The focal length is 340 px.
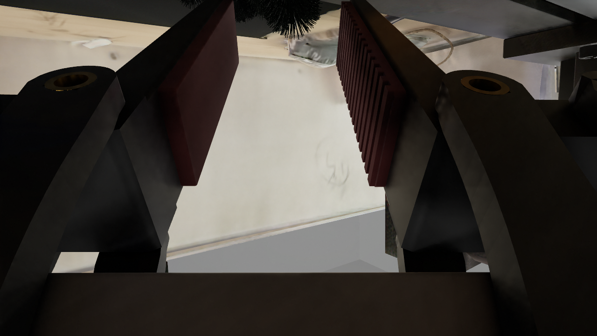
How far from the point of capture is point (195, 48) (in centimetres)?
7.2

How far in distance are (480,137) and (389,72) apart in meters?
0.032

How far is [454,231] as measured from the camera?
0.055m

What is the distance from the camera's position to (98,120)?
0.125ft

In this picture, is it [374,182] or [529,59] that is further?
[529,59]

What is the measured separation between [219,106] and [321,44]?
0.349 m

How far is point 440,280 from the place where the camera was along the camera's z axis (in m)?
0.026

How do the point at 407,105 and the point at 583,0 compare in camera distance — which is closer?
the point at 407,105

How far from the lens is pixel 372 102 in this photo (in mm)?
67

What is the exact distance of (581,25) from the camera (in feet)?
0.727

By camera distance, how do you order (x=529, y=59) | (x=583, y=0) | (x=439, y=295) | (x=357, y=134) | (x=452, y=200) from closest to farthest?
(x=439, y=295), (x=452, y=200), (x=357, y=134), (x=583, y=0), (x=529, y=59)

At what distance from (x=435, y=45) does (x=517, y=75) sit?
0.136 m

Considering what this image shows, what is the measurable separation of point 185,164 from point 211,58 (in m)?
0.030

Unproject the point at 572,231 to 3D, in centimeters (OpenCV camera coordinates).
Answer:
(2.0, 0.5, 2.5)

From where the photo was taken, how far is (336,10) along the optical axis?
306 millimetres

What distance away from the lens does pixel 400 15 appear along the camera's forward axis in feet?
0.653

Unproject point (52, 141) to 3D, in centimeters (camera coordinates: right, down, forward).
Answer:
(-2.4, -0.3, 3.3)

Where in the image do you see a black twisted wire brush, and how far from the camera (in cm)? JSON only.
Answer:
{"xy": [285, 8], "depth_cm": 11.5}
